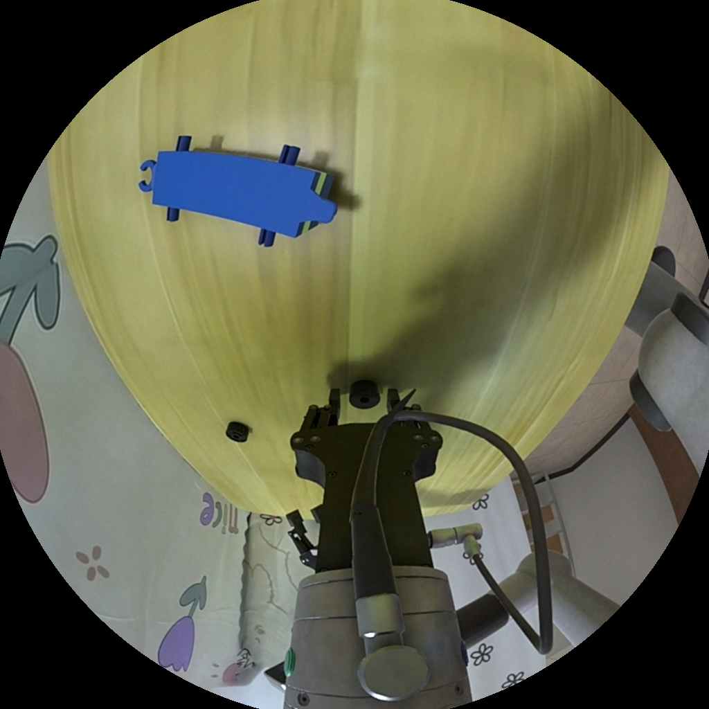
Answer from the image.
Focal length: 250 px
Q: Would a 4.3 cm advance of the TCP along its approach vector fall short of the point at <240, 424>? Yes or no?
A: no
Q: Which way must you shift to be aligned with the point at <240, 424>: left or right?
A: left
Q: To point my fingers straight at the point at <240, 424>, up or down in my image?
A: down
